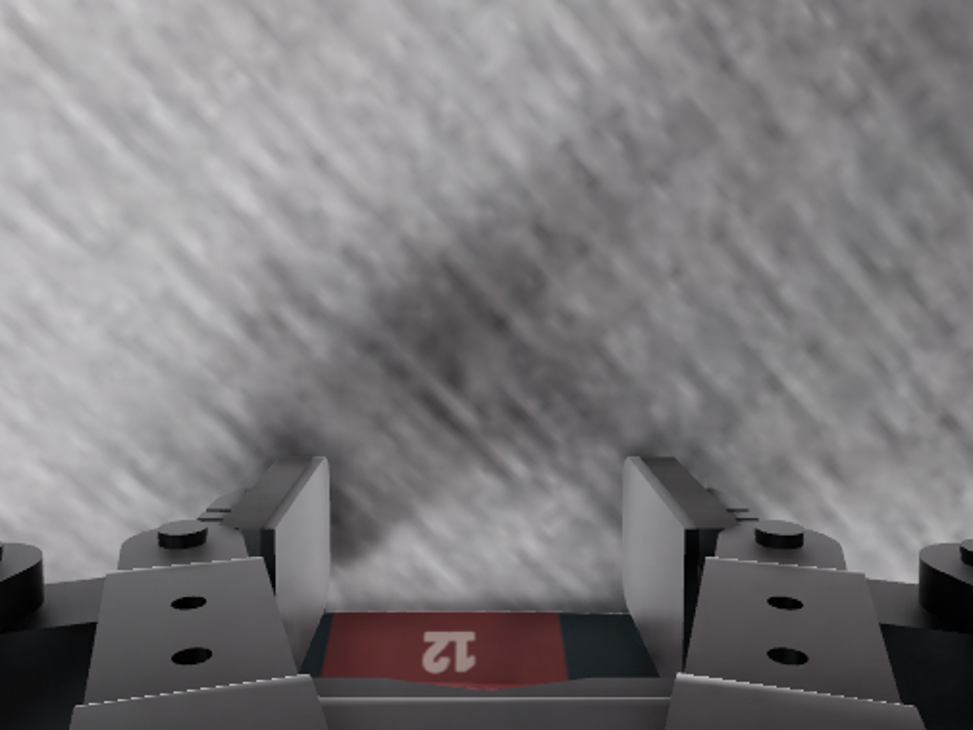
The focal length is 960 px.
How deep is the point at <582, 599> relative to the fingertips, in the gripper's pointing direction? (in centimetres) 1.2 cm
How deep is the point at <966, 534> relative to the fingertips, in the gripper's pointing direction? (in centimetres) 0.9 cm
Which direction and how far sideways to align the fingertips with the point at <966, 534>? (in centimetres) right by 7.5 cm
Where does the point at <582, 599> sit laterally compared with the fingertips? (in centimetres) right by 1.7 cm
